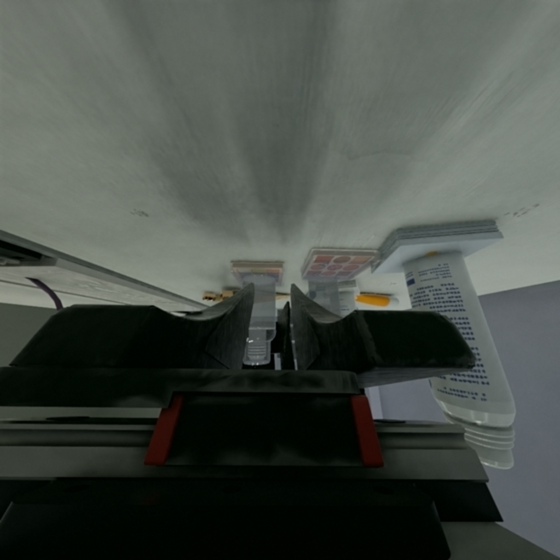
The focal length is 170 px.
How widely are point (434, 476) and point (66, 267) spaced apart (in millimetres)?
332

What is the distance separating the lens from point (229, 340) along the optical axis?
85 mm

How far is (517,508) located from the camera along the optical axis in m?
0.35

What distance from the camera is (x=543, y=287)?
12.35 inches

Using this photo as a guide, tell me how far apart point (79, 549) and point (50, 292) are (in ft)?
1.25

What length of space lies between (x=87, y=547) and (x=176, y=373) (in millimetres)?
16

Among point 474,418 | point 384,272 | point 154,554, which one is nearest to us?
point 154,554

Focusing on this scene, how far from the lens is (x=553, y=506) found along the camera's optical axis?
303mm

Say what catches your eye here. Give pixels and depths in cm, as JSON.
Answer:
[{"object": "orange tube", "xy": [380, 301], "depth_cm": 36.8}, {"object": "colourful eyeshadow palette", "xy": [252, 266], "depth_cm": 20.7}]

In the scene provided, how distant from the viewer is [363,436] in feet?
0.08

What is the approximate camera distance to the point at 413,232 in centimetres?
14.1

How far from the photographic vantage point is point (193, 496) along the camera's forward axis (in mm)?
20

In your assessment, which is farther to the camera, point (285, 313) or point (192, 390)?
point (285, 313)

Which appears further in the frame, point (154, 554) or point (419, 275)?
point (419, 275)

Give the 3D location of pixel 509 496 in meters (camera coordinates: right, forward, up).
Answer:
(0.490, 0.360, -0.462)

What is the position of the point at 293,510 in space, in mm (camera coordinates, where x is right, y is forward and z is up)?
(1, 19, -25)

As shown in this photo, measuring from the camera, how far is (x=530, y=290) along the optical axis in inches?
13.03
